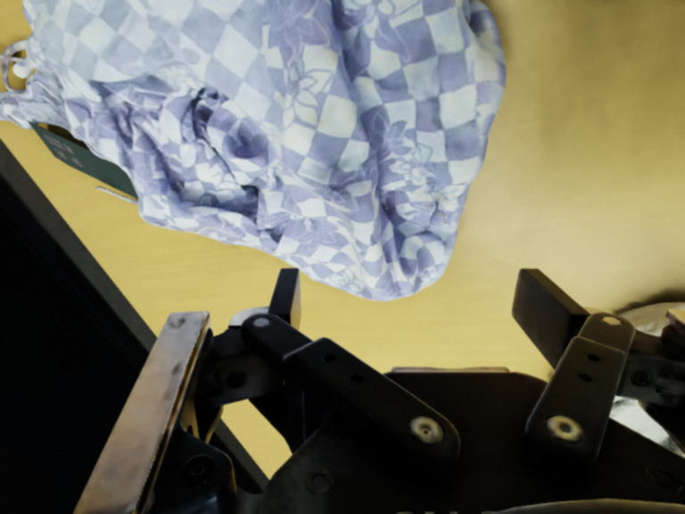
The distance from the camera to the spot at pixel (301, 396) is 9.4 centimeters.
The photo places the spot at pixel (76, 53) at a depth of 19.3 centimeters.
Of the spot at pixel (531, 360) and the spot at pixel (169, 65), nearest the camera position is the spot at pixel (169, 65).
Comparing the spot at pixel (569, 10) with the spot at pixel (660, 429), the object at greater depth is the spot at pixel (660, 429).
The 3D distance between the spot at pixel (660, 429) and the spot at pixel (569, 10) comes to 27.4 centimeters.
